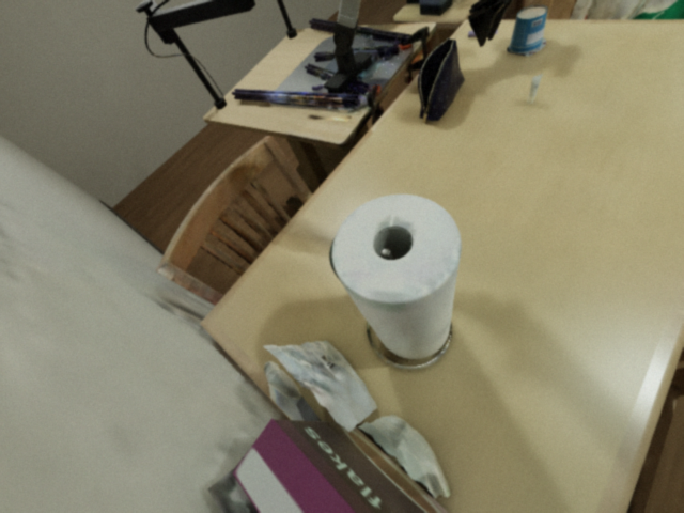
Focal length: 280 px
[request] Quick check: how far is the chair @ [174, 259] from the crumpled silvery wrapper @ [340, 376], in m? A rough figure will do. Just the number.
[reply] 0.50
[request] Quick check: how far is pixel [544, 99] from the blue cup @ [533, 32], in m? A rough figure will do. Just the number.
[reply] 0.23
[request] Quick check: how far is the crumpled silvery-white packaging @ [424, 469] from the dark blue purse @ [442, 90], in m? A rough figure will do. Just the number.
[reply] 0.81
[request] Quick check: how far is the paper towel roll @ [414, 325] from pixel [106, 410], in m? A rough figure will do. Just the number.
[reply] 0.31
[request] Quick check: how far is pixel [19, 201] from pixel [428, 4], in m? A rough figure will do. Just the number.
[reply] 2.13
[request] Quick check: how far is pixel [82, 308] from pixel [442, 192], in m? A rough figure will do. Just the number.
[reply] 0.70
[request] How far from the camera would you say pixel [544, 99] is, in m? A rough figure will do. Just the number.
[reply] 0.72
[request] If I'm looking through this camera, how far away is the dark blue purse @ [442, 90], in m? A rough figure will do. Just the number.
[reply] 0.74
